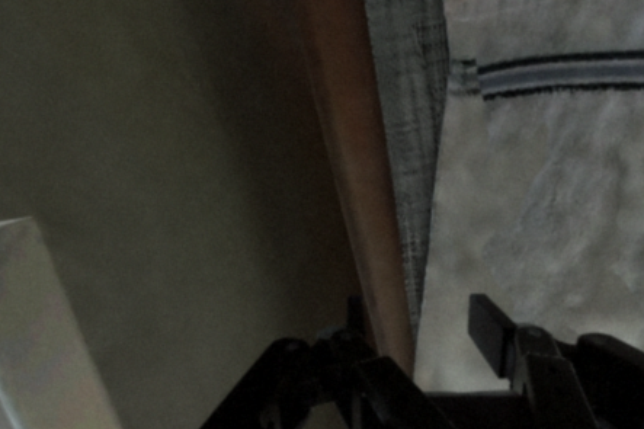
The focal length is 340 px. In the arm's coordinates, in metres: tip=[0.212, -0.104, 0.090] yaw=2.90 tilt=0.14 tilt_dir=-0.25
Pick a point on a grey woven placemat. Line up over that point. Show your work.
Grey woven placemat: pixel (415, 76)
Spot straight below the gripper: (411, 284)
Offset right in the image ≈ -0.002 m
Offset up in the image ≈ 0.116 m
Image right, in the arm's axes = (cos(yaw), sin(yaw)) = (cos(2.90), sin(2.90)) = (-0.971, 0.239)
Image up, in the arm's axes = (-sin(yaw), cos(yaw)) = (-0.239, -0.971)
Move = offset right × image right + offset up × image up = -0.002 × (-0.971, 0.239) + 0.116 × (-0.239, -0.971) = (-0.026, -0.113) m
Target = tip + move = (0.212, -0.104) + (-0.026, -0.113) = (0.186, -0.217) m
Distance to move = √((-0.026)² + (-0.113)²) = 0.116 m
Already lined up (within 0.02 m)? 0.116 ≥ 0.02, so no
